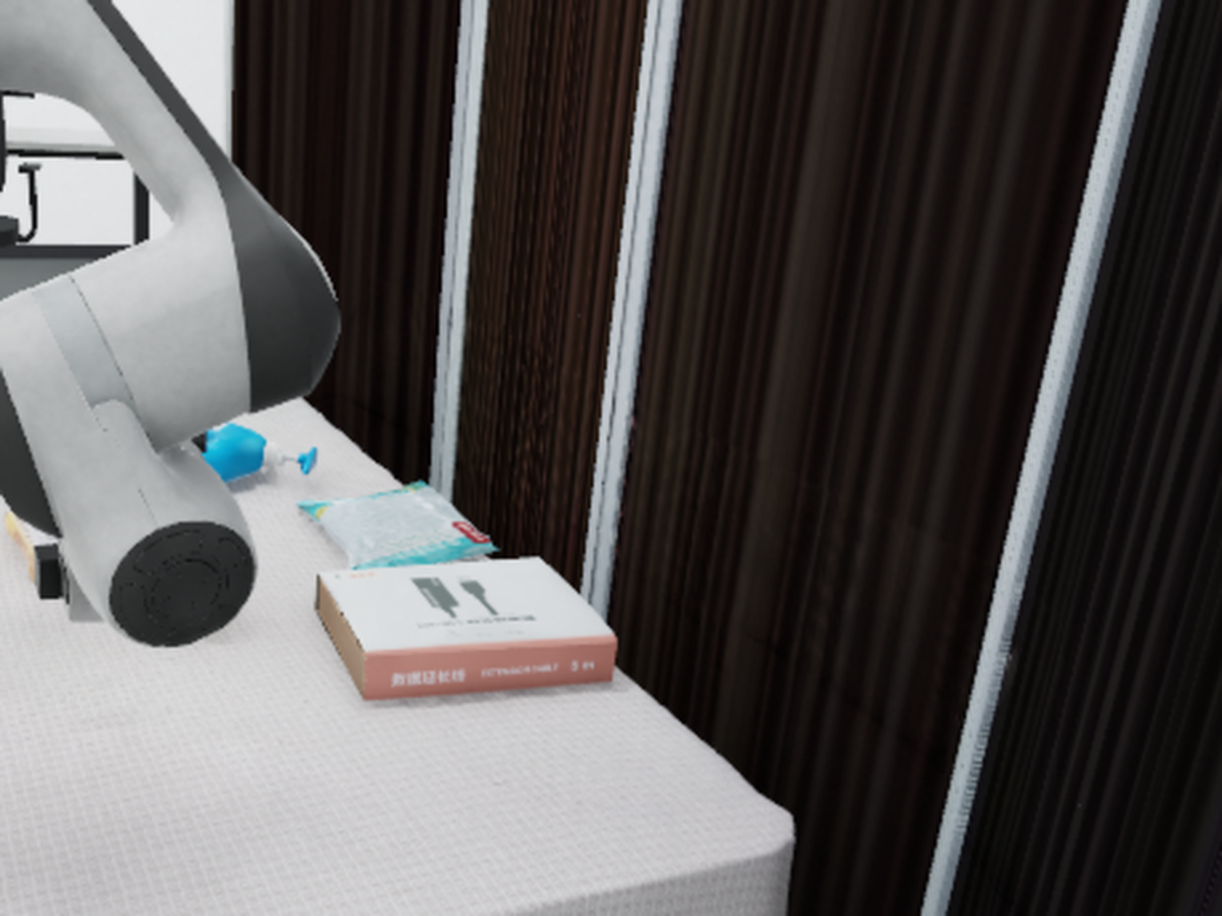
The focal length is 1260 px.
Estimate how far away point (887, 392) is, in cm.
108.0
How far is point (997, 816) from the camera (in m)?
0.969
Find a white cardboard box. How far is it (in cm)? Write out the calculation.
Position in the image: (376, 640)
Endpoints: (330, 637), (601, 619)
Size in pixels = sqrt((601 - 330)**2 + (637 - 619)**2) = 272 px
True size ~ 23.0 cm
Distance from the camera = focal length * true size / size in pixels = 1260 * 23.0 / 272 = 106.5 cm
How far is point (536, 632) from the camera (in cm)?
104.0
